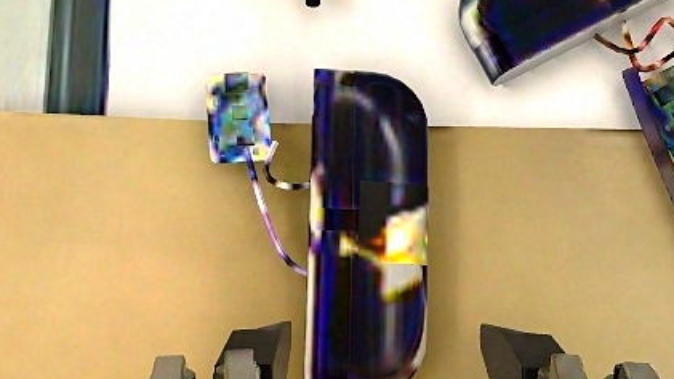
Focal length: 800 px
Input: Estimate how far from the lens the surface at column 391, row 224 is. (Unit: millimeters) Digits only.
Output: 249
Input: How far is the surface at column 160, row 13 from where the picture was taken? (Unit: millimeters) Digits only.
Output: 282
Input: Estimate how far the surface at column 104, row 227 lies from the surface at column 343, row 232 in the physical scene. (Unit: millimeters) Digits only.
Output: 78
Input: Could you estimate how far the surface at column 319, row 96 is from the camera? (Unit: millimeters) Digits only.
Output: 254
